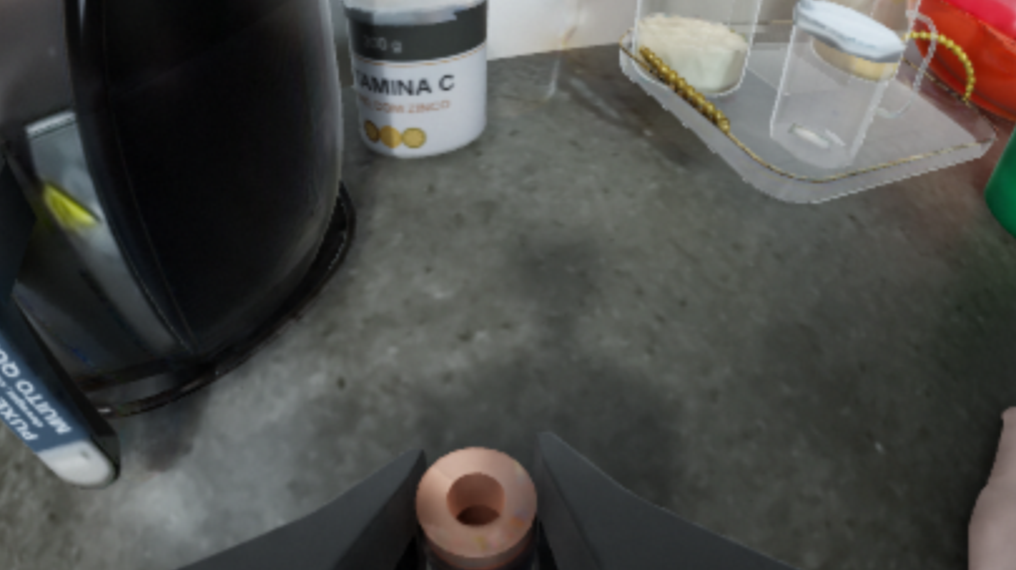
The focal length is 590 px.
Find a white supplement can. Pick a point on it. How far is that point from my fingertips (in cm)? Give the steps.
Where the fingertips would meet: pixel (480, 474), depth ≈ 9.1 cm
White supplement can: pixel (390, 66), depth ≈ 33.6 cm
Ahead = object depth - fingertip depth = 33.6 - 9.1 = 24.5 cm
Right of the fingertips ≈ -6.4 cm
Down from the fingertips ≈ -16.2 cm
Total distance = √(ahead² + right² + down²) = √(24.5² + (-6.4)² + (-16.2)²) = 30.1 cm
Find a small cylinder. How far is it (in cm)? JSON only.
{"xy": [485, 551], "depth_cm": 7.0}
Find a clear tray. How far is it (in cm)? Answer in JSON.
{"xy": [716, 119], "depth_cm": 36.6}
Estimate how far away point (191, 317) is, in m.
0.226
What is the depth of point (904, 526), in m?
0.204
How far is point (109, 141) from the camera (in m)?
0.149
